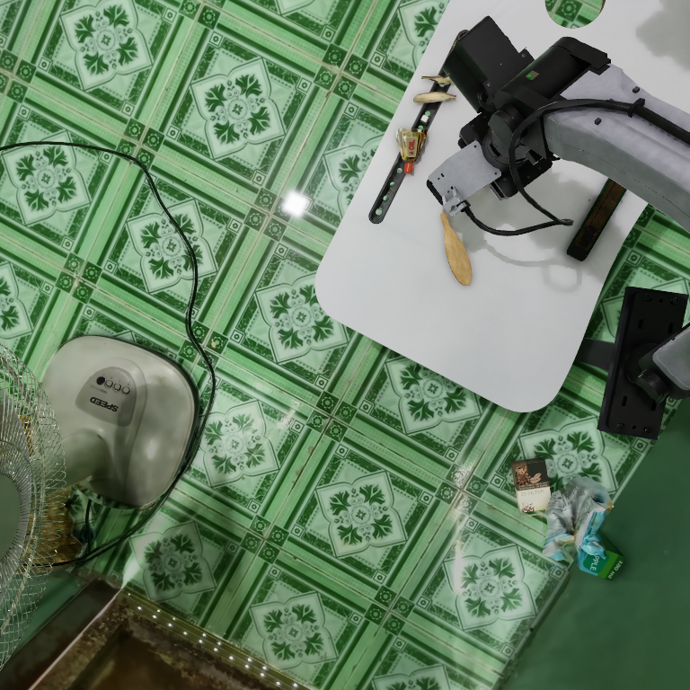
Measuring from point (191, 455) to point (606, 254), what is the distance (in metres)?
0.845

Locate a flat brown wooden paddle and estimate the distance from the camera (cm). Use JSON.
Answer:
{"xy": [461, 268], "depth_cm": 70.6}

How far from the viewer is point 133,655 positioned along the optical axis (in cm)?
97.2

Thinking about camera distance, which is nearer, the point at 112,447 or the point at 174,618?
the point at 112,447

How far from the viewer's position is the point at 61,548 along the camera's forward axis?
1.056m

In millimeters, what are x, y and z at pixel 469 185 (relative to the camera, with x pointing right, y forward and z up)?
(149, 594, 191)

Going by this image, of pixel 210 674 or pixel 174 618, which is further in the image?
pixel 174 618

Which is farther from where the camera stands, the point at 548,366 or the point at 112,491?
the point at 112,491

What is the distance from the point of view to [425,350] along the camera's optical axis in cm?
73.1

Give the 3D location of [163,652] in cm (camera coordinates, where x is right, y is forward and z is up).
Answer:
(-36.7, 100.8, -62.5)

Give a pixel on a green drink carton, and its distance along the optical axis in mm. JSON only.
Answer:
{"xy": [610, 570], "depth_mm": 861}

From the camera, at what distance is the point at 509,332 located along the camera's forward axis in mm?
717

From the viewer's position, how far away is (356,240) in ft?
2.382

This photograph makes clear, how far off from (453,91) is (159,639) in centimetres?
113.8

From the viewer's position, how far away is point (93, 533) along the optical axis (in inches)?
42.39

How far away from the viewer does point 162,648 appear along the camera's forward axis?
3.329 feet

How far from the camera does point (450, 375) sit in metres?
0.731

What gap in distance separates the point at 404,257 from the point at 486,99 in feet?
0.856

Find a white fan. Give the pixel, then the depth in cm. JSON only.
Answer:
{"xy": [84, 431], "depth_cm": 96.5}

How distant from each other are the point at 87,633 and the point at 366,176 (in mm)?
975
